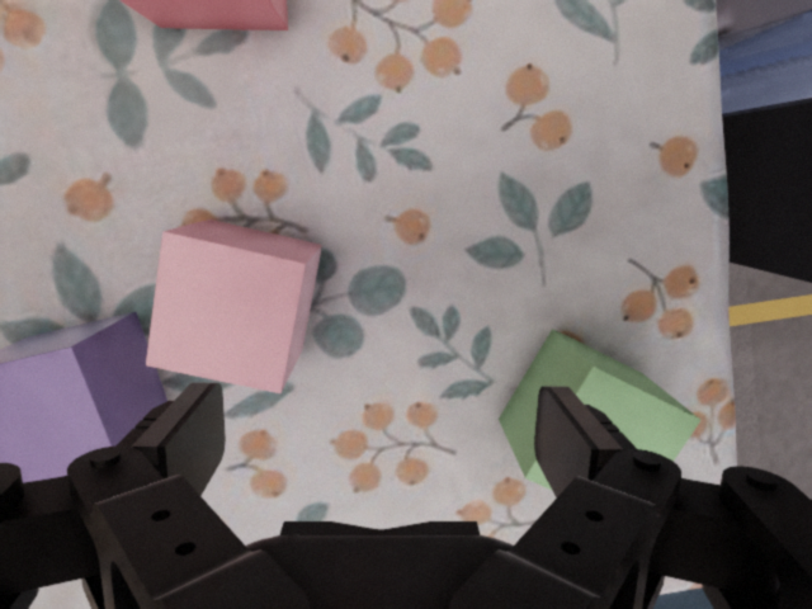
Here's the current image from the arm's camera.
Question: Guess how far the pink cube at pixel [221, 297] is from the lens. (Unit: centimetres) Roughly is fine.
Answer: Roughly 26 cm from the viewpoint.

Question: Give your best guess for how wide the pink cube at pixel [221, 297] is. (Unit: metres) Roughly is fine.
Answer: I'd estimate 0.08 m.

